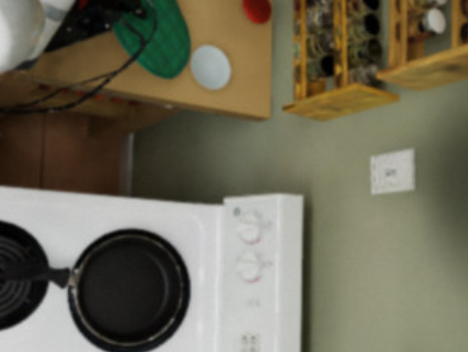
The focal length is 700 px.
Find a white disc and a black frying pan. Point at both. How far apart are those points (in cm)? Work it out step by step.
White disc: pixel (218, 73), depth: about 151.2 cm
Black frying pan: pixel (133, 278), depth: about 135.5 cm
Difference in the image plane: about 45.3 cm
Depth difference = 151.2 - 135.5 = 15.7 cm
Straight-line distance = sqrt(difference in the image plane^2 + depth difference^2) = sqrt(45.3^2 + 15.7^2) = 47.9 cm
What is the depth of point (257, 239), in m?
1.319
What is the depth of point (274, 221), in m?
1.301
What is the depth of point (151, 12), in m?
1.385
